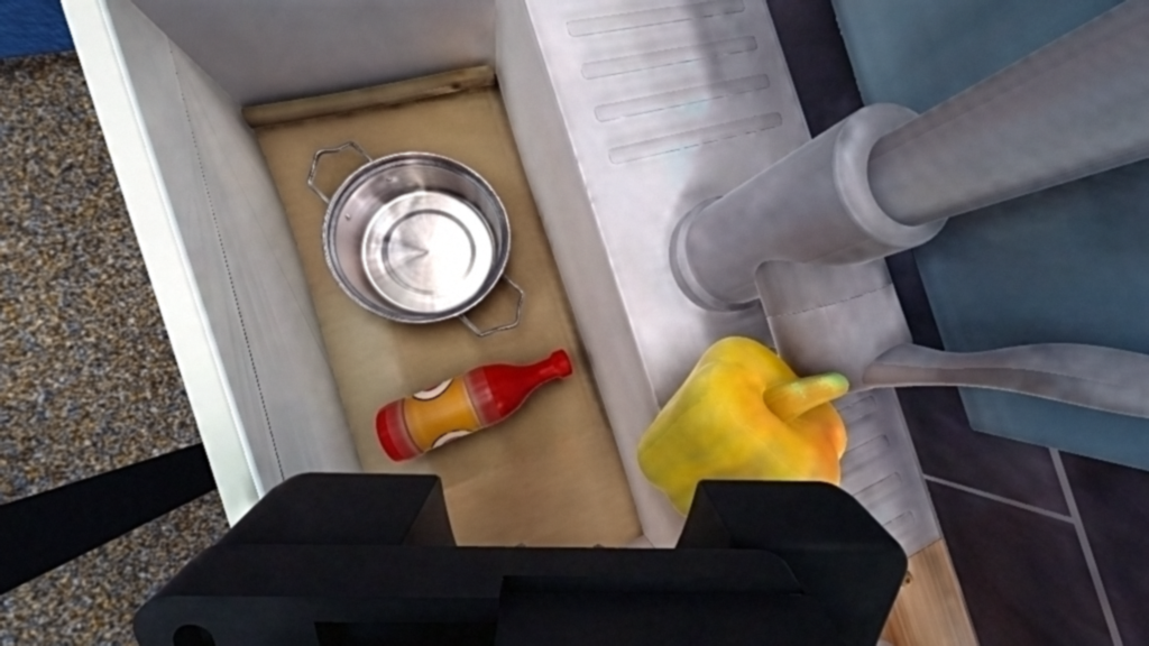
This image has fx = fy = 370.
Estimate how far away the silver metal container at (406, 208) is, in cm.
21.2
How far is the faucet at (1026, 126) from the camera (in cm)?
6.6
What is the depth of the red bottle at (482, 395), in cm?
19.0
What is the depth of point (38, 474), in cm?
52.0
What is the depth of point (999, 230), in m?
0.099
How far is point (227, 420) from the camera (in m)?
0.131
